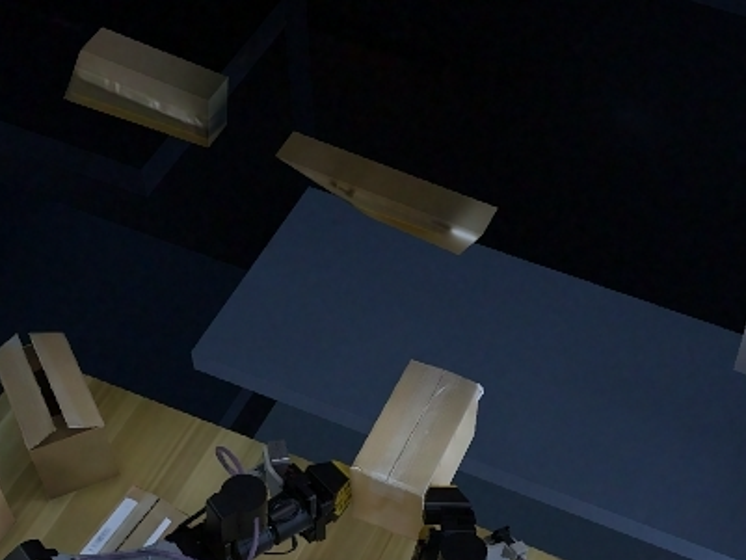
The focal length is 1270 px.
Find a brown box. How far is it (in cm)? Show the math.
Position in the image: (426, 397)
Opposite edges: (375, 526), (452, 372)
Apparent size = sqrt((452 - 375)^2 + (526 - 372)^2) = 172 px
Real size: about 23.1 cm
Depth = focal length * real size / apparent size = 1270 * 23.1 / 172 = 170.6 cm
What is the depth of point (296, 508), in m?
1.582
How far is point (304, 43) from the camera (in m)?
1.950
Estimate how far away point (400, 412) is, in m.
1.669
